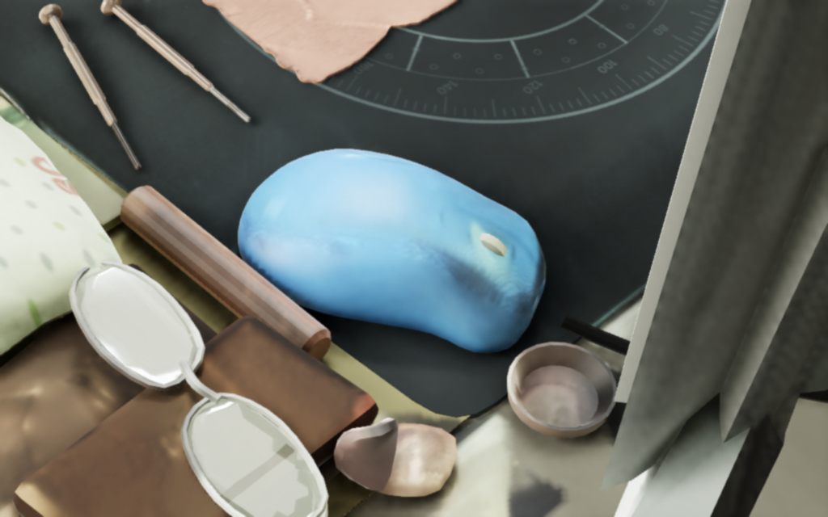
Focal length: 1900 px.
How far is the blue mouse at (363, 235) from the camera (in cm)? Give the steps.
True span ≈ 12.1 cm
Edges: (245, 205), (544, 282)
Apparent span = √((544 - 245)² + (282 - 205)²) = 309 px
Depth = focal length · true span / apparent span = 1900 · 12.1 / 309 = 74.4 cm
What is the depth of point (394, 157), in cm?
75.6
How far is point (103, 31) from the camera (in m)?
0.837
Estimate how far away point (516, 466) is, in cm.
70.2
